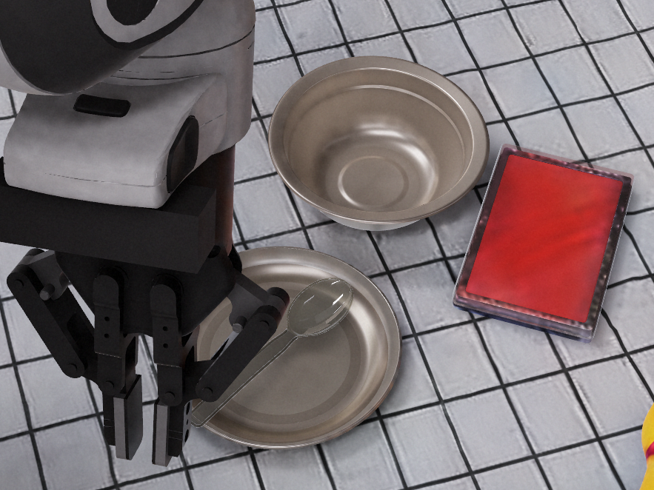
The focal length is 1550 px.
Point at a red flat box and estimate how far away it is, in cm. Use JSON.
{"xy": [546, 209], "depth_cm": 94.5}
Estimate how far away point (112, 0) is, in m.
0.517
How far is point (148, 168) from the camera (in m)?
0.575
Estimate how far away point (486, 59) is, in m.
1.036
